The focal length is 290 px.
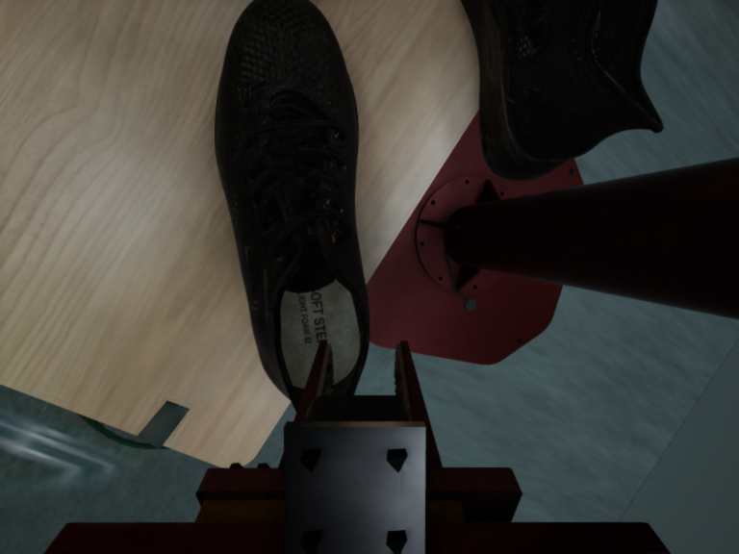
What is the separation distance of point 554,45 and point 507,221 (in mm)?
263

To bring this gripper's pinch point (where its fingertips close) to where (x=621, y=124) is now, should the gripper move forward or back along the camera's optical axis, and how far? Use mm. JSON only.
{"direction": "forward", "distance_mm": 30}

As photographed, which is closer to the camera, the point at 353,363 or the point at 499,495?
the point at 499,495

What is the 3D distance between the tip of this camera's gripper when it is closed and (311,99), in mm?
152

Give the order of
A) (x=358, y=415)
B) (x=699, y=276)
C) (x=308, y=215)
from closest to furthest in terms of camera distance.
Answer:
(x=358, y=415)
(x=308, y=215)
(x=699, y=276)

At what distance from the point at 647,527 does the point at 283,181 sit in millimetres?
170

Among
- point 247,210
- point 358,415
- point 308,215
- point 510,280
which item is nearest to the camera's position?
point 358,415

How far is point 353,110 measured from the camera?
0.647ft

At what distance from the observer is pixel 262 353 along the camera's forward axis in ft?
0.634

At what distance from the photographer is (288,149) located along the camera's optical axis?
16.1 centimetres

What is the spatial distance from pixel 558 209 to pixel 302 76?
1.035ft

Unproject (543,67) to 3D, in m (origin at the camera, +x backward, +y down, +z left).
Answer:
(-0.192, -0.138, -0.114)

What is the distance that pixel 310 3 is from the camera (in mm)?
176

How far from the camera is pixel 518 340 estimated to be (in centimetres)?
70.6

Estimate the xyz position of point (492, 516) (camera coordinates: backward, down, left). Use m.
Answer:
(-0.084, 0.069, -0.035)

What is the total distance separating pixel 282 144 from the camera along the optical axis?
0.514 ft

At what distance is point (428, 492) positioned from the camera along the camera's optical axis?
0.079 m

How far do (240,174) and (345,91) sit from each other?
0.088 metres

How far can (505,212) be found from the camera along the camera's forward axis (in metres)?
0.439

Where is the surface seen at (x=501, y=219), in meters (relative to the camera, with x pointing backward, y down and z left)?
(-0.438, -0.086, -0.199)

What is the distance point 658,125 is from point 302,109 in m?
0.205

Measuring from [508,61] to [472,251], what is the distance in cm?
33.4

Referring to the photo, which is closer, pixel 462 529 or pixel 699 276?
pixel 462 529

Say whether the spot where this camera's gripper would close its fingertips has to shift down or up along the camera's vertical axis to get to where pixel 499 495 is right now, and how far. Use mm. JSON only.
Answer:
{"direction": "down", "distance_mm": 17}

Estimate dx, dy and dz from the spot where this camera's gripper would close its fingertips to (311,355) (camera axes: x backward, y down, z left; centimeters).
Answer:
(-8.2, 2.0, 4.4)

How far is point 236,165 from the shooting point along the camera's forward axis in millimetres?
170

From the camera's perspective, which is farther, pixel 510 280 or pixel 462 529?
pixel 510 280
